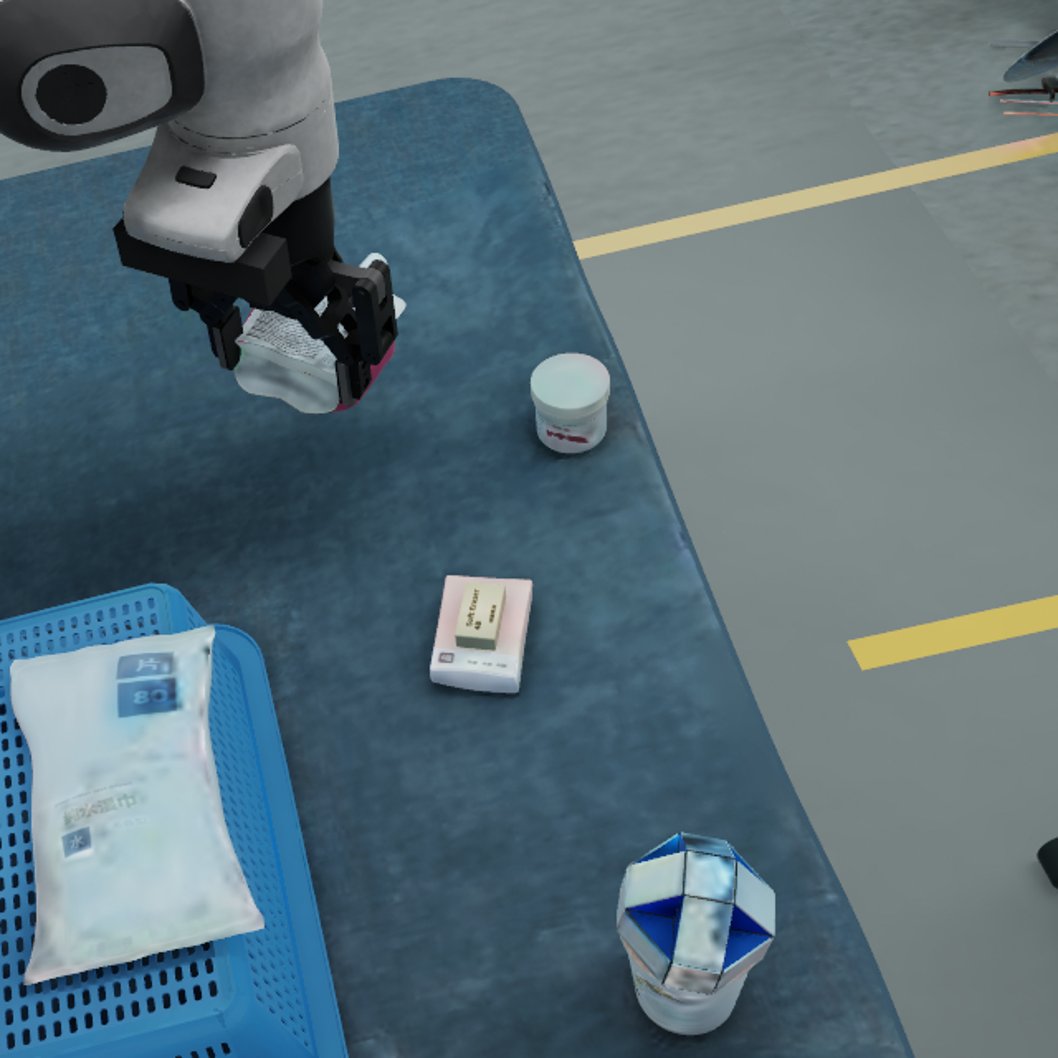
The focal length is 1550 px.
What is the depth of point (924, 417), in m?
2.027
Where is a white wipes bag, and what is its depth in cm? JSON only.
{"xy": [129, 893], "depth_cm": 75.1}
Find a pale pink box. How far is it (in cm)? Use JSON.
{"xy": [508, 648], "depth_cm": 94.4}
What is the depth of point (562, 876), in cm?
86.7
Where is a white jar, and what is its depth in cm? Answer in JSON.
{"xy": [576, 430], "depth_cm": 104.9}
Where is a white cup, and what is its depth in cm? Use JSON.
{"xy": [673, 1005], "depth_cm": 76.8}
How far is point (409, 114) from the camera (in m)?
1.343
